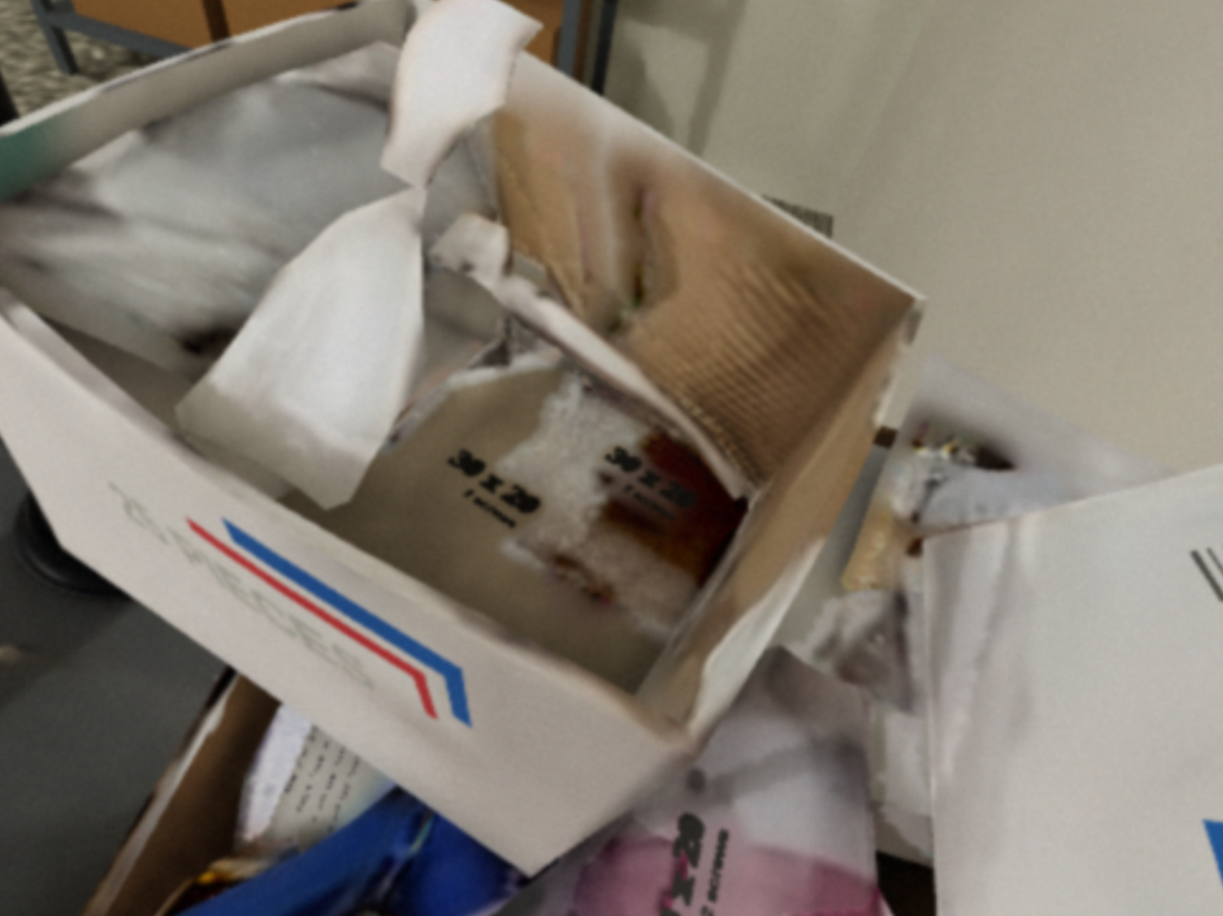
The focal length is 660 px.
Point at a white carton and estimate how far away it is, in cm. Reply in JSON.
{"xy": [572, 529], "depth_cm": 16.9}
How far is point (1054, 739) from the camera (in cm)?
9.7
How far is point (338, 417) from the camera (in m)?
0.11
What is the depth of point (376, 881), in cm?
13.1
